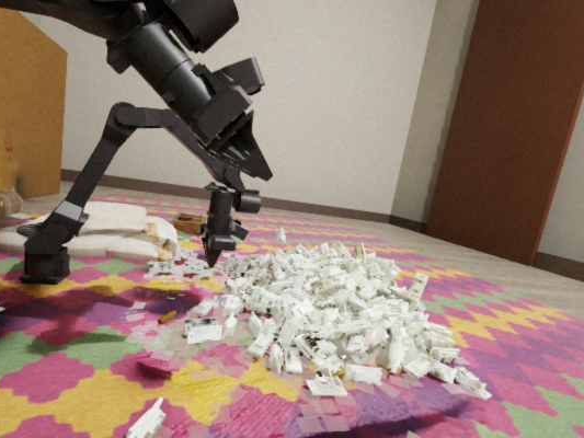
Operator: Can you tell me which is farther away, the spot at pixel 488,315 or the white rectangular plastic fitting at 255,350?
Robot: the spot at pixel 488,315
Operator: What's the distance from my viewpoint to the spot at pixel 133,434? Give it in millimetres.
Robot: 250 millimetres
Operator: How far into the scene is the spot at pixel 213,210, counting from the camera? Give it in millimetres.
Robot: 695 millimetres
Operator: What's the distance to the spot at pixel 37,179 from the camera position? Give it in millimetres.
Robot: 1328 millimetres
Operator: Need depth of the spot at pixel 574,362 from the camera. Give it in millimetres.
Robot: 637 millimetres
